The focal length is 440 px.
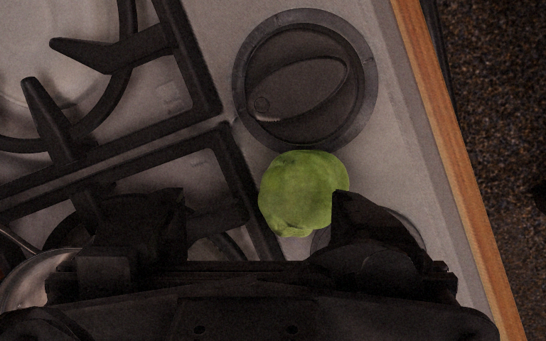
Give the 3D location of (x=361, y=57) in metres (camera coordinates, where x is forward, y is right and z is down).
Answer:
(0.168, 0.034, -0.043)

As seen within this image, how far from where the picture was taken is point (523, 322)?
0.742m

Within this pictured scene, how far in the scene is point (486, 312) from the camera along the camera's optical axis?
0.191 m

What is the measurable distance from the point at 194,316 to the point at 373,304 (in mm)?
34

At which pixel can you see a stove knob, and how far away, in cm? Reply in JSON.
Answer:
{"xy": [290, 98], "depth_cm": 15.7}

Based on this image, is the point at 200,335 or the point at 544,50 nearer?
the point at 200,335

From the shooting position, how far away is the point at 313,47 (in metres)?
0.161

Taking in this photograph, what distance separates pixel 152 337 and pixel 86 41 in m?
0.129

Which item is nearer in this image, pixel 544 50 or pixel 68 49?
pixel 68 49

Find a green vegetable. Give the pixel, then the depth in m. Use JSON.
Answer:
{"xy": [294, 180], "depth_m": 0.155}

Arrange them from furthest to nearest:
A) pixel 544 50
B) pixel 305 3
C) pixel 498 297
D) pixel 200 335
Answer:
pixel 544 50, pixel 498 297, pixel 305 3, pixel 200 335

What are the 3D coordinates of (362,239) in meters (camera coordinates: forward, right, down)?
(0.094, 0.019, 0.015)

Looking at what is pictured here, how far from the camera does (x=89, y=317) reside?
3.39 inches

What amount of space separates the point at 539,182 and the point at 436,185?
61.1 cm

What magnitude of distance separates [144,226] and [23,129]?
0.133 metres

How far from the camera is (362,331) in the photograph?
87 mm

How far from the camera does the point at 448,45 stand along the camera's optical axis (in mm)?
658

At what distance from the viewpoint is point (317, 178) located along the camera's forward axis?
0.154 metres

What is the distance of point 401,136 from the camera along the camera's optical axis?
0.175m
